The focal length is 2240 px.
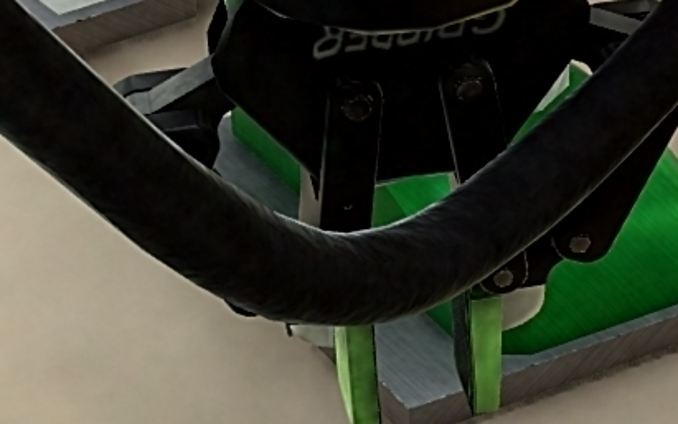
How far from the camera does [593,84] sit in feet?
1.615

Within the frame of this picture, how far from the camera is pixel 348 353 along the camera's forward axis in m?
0.538

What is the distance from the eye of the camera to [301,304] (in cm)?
42.4

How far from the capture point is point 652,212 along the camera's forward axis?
73.0cm

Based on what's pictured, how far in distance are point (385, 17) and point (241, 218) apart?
7.3cm

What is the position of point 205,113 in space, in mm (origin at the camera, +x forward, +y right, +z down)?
(499, -30, -22)

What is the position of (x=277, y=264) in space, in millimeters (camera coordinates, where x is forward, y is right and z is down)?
(414, -11, 10)

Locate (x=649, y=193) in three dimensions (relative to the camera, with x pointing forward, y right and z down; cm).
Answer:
(73.1, 10.1, -0.6)

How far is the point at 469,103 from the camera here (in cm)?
49.5

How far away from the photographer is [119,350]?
749 mm

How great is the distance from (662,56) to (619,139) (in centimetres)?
2.0

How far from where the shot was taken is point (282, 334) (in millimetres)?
755

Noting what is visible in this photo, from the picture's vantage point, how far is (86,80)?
37.4 cm

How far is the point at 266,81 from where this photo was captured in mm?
492
